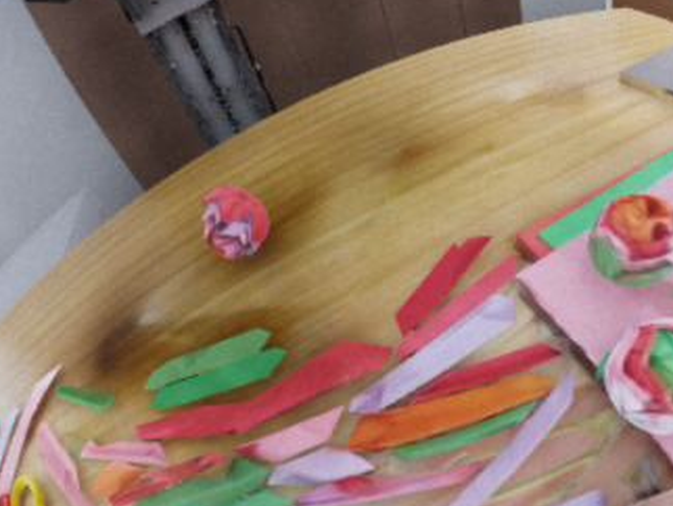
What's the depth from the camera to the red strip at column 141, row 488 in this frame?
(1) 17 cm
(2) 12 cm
(1) 17 cm
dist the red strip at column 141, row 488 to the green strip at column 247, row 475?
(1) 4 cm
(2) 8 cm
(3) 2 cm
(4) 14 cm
(2) 8 cm
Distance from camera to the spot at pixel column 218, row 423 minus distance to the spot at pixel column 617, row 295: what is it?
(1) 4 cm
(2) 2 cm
(1) 4 cm
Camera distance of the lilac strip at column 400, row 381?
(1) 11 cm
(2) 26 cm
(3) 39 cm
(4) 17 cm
(4) 17 cm
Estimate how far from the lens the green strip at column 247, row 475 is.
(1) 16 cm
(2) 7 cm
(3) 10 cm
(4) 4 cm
(1) 16 cm
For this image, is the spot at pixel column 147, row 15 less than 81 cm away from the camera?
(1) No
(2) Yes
(2) Yes
